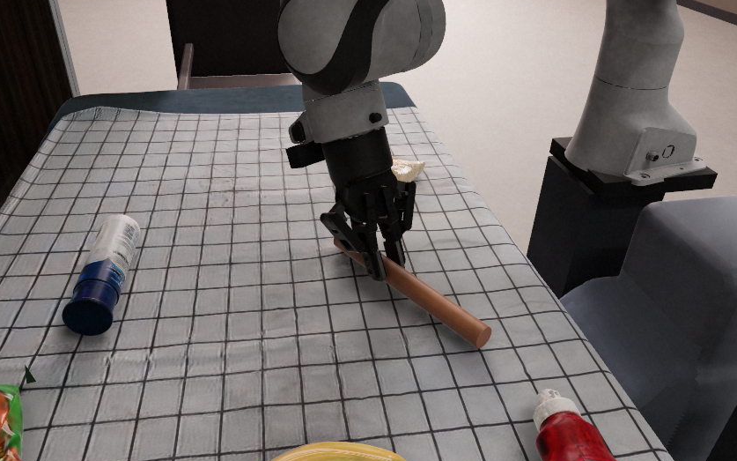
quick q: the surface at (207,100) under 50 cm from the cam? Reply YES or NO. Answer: NO
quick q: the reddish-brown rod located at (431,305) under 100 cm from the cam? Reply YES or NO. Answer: YES
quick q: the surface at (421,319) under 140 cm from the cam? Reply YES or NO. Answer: YES
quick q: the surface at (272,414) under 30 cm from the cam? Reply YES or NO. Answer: NO
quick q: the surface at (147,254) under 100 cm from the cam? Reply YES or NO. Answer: YES
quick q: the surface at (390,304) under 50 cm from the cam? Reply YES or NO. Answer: NO
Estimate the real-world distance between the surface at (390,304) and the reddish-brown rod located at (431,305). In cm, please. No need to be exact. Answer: 6 cm
